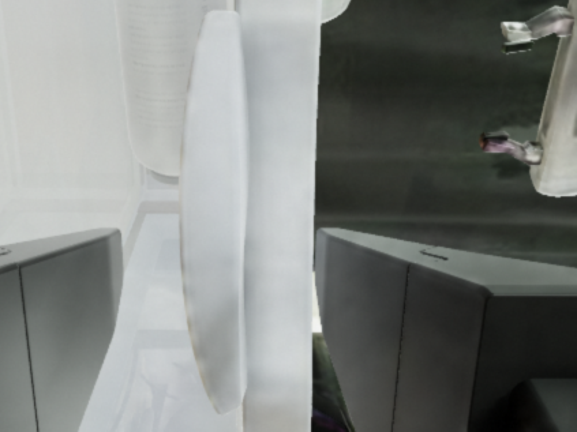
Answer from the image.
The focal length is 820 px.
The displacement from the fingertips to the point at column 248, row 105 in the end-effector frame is 0.01 m to the right, 0.02 m up and 0.02 m forward.
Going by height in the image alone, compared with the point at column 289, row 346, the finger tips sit higher.
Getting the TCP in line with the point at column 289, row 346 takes 0.01 m to the right and 0.03 m down.
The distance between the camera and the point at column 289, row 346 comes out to 0.18 m.
